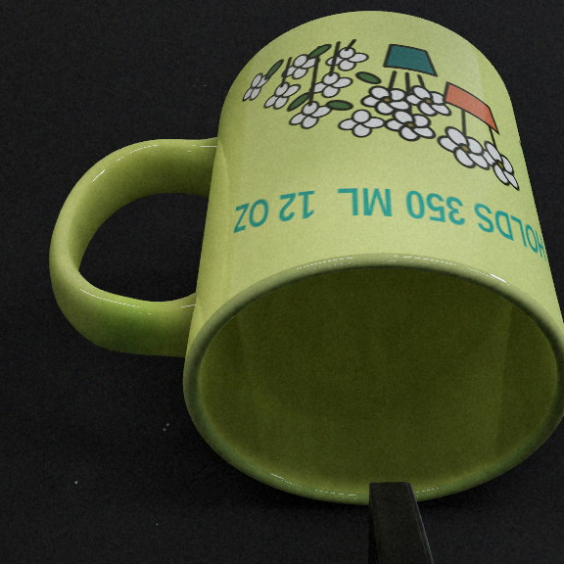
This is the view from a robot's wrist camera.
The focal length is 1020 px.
(1) Quick one: lateral offset from the jaws to the point at (25, 307)? Reply in plain English.
Solution: Probably 11.4 cm to the left.
(2) In the end effector's frame, what's the up/down move from the current aim to the point at (25, 307)? Reply in plain English.
Solution: Just 0.9 cm up.
(3) how far is the yellow mug at (442, 369) in front of gripper along the direction its pointing
Reply in plain English.
Solution: 10.9 cm in the pointing direction.
